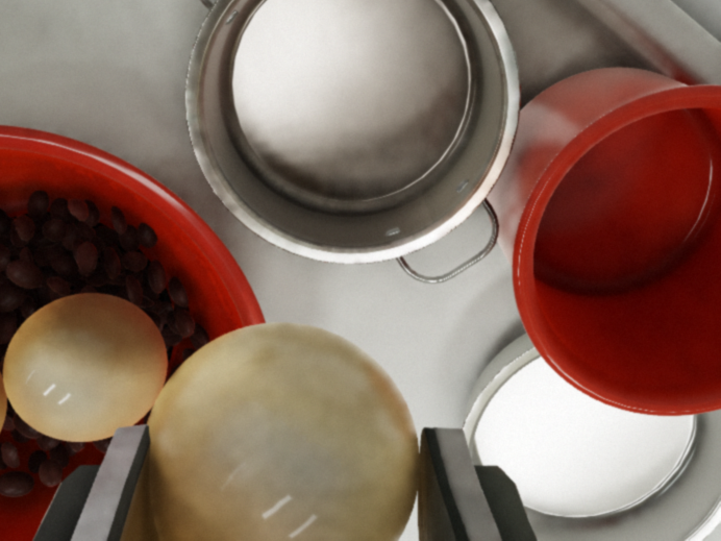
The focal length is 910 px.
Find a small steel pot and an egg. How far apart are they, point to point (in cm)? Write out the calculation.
Small steel pot: at (320, 47), depth ≈ 29.9 cm
Egg: at (72, 389), depth ≈ 25.0 cm
Difference across the image ≈ 12.5 cm
Depth difference = 29.9 - 25.0 = 4.9 cm
Total distance = √(difference across the image² + depth difference²) = √(12.5² + 4.9²) = 13.4 cm
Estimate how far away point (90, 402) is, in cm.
25.4
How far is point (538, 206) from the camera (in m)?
0.232
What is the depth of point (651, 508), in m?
0.346
